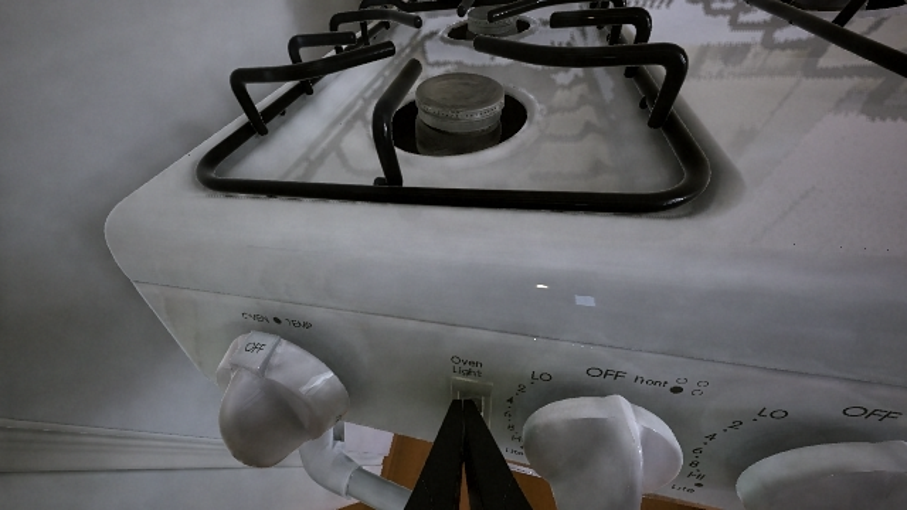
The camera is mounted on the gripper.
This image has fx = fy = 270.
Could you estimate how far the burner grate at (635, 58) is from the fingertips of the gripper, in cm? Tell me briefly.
approx 15.2 centimeters
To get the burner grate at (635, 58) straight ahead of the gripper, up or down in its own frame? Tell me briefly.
You'd move up.
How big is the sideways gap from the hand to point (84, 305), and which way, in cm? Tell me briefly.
24.8 centimeters to the left, approximately.
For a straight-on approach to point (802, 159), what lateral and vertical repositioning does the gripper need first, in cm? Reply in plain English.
11.8 centimeters to the right and 9.7 centimeters up in the tool frame.
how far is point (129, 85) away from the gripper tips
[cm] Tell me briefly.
About 30.3 centimeters from point (129, 85).
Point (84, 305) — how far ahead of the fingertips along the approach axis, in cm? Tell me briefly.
7.2 centimeters ahead.
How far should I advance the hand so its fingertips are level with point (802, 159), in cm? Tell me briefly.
1.4 centimeters forward.
